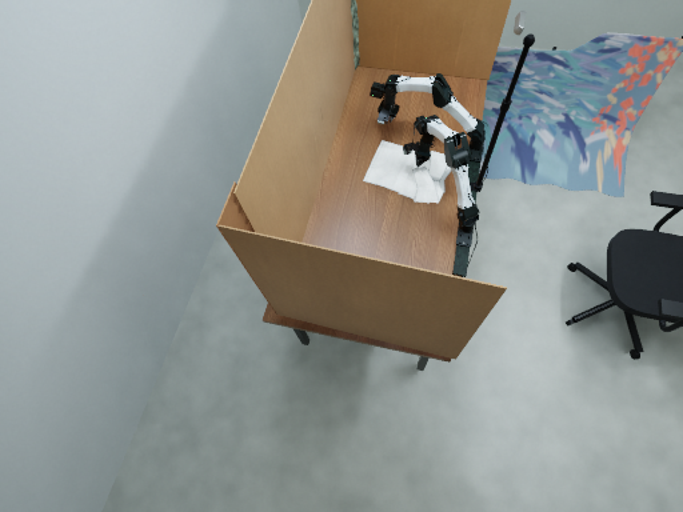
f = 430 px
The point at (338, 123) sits 2.40 m from the camera.
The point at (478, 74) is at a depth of 2.45 m.
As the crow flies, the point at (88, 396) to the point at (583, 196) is 3.18 m.
